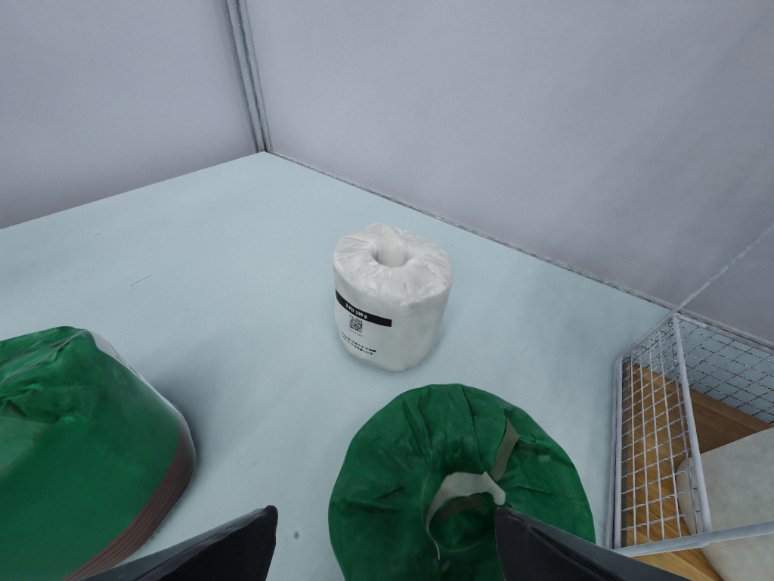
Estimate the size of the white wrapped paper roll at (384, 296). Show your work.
Physical span ≈ 13.8 cm
Edges: (365, 363), (404, 229)
Span in the image = √((404 - 365)² + (363 - 229)²) = 140 px
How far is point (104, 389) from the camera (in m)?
0.149
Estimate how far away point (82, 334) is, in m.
0.157
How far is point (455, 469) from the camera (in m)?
0.145
